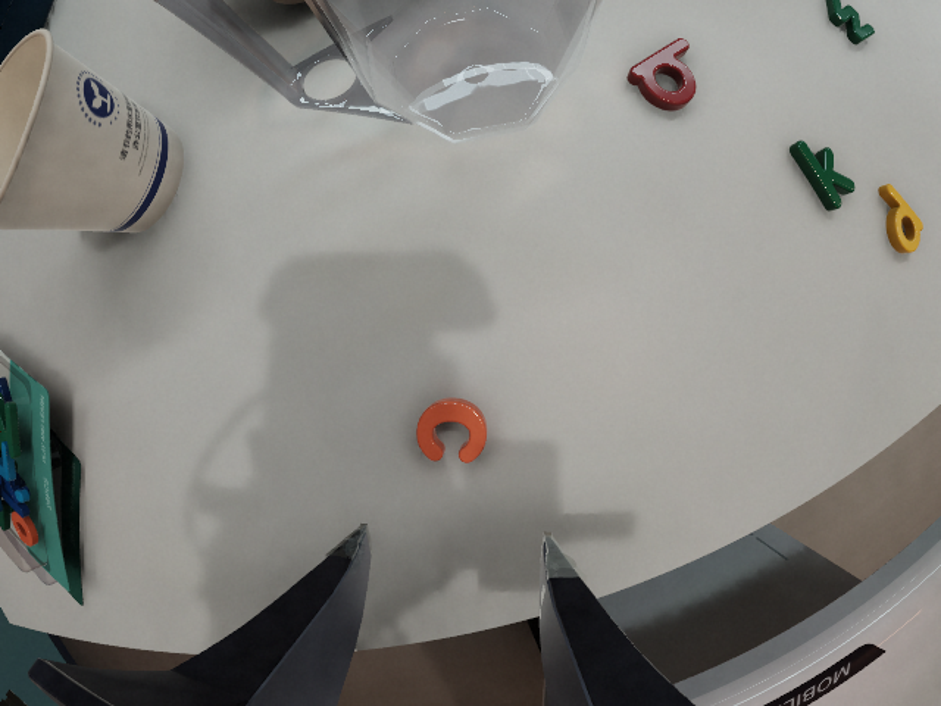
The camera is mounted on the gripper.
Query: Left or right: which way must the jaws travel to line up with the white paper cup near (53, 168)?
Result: left
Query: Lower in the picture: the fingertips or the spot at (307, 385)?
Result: the fingertips
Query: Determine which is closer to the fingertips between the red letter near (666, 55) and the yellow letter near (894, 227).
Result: the red letter
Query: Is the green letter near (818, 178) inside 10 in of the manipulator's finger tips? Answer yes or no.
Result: yes
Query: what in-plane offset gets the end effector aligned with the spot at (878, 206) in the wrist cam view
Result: right: 7.3 in / up: 3.9 in
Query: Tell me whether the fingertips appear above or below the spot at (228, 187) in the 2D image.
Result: below
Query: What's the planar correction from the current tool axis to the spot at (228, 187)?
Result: left: 3.9 in / up: 3.6 in
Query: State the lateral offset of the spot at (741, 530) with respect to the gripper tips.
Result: right: 4.4 in
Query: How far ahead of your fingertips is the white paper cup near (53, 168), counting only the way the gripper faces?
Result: about 0.4 in
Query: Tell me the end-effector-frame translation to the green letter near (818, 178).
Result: right: 5.4 in / up: 4.0 in / forward: 2.8 in
